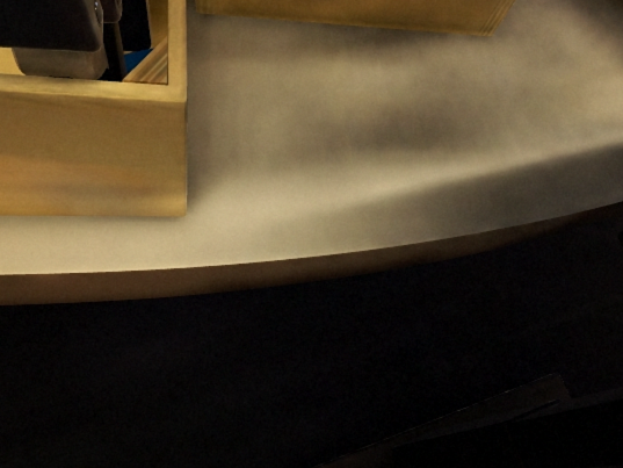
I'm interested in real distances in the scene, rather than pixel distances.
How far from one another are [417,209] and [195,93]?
96 mm

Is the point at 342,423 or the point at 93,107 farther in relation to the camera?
the point at 342,423

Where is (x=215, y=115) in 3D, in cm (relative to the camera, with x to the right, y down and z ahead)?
(-3.6, -4.5, 20.5)

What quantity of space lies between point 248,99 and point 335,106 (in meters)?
0.035

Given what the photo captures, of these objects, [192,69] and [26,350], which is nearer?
[192,69]

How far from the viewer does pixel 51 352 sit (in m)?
0.860

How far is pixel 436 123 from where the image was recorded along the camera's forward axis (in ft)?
0.743

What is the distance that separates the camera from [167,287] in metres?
0.191

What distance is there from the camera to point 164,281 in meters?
0.186

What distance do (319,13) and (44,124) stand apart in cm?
13.7

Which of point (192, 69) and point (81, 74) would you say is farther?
point (192, 69)

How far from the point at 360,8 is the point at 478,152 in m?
0.081

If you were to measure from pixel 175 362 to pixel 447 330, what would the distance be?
0.493m

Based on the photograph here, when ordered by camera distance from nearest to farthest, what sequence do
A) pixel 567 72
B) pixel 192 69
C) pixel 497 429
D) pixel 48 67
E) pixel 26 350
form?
pixel 48 67 → pixel 192 69 → pixel 567 72 → pixel 497 429 → pixel 26 350

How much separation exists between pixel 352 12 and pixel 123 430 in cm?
77.9

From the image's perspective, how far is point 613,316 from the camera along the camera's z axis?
1105mm

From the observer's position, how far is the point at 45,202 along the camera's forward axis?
16.7 cm

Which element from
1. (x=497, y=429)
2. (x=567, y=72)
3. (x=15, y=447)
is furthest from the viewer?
(x=15, y=447)

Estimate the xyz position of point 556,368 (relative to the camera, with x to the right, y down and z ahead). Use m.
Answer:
(0.476, 0.261, 1.026)

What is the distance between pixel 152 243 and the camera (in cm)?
17.9

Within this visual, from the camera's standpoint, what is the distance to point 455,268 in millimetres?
1073

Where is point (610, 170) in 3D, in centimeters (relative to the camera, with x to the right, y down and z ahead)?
(13.6, -2.9, 23.7)

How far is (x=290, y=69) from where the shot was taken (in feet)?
0.728
